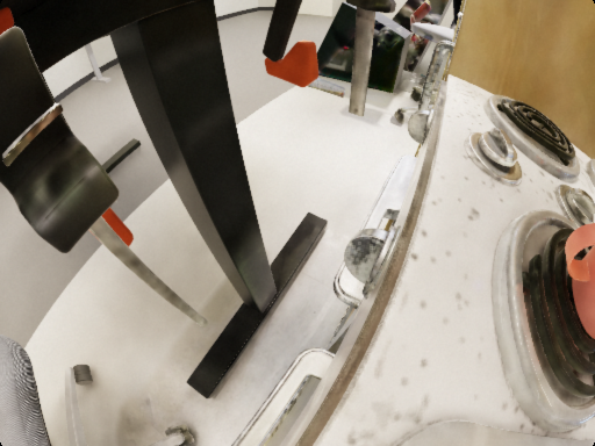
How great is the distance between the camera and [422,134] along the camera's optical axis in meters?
0.26

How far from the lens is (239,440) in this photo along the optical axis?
0.15m

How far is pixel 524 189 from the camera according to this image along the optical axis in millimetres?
131

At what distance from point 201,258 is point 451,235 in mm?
737

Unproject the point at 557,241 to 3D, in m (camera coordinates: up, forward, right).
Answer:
(-0.010, 0.087, 0.142)

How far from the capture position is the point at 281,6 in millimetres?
205

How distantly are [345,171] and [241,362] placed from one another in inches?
29.40

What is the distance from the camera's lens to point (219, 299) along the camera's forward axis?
0.67m

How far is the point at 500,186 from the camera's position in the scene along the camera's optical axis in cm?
13.2

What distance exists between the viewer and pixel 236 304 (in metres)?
0.66

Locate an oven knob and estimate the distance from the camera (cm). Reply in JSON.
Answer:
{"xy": [365, 268], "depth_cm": 16.6}

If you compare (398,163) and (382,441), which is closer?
(382,441)

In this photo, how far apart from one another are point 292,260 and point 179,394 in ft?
1.58

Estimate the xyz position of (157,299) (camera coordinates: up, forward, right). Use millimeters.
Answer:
(-227, 657, -417)

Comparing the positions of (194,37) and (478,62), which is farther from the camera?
(478,62)

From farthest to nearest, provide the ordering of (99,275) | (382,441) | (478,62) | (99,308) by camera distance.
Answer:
(99,275) → (99,308) → (478,62) → (382,441)

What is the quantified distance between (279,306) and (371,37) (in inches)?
24.52

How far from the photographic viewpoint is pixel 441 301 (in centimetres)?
9.2
